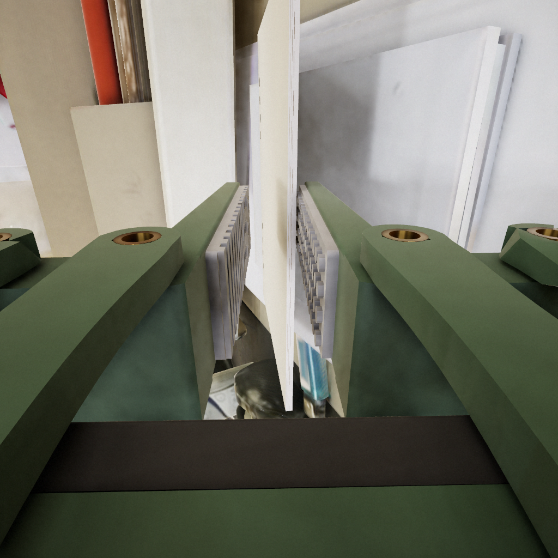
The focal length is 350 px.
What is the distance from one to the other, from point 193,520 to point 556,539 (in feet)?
0.06

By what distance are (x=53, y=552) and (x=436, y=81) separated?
11.9 centimetres

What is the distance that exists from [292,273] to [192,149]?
0.13m

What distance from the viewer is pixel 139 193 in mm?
247

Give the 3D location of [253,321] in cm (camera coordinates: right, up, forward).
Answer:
(-2.4, -4.0, 33.1)

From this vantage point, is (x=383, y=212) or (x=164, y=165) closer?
(x=383, y=212)

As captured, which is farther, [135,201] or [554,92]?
[135,201]

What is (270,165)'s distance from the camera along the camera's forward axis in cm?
15.1

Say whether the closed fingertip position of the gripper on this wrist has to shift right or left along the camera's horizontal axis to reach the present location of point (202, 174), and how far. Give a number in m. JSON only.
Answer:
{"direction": "left", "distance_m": 0.045}

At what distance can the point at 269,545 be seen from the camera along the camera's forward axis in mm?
17

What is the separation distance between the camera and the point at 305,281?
0.09 m

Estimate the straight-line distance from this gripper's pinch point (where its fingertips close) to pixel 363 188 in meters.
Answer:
0.04

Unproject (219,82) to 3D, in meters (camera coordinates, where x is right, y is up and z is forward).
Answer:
(-0.034, 0.113, 0.203)

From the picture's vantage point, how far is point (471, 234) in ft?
0.35

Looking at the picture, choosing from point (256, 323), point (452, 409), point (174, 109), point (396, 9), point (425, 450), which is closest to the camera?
point (425, 450)

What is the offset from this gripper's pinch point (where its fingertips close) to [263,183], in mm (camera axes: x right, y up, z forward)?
(-6, 31, 70)

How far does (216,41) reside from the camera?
0.19 meters

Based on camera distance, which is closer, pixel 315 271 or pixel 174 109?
pixel 315 271

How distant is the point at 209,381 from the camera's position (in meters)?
0.06

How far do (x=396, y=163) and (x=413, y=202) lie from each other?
0.01m

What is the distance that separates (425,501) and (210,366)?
0.154ft

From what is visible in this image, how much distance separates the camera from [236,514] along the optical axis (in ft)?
0.06

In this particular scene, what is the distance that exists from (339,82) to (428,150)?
52 mm

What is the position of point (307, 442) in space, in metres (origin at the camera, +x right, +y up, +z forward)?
(0.002, -0.010, 0.023)

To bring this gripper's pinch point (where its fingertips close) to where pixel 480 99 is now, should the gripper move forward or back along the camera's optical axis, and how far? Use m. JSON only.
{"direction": "back", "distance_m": 0.030}

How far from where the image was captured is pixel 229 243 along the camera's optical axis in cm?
6.6

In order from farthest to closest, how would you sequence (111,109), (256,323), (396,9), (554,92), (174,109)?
(256,323) > (111,109) > (174,109) > (396,9) > (554,92)
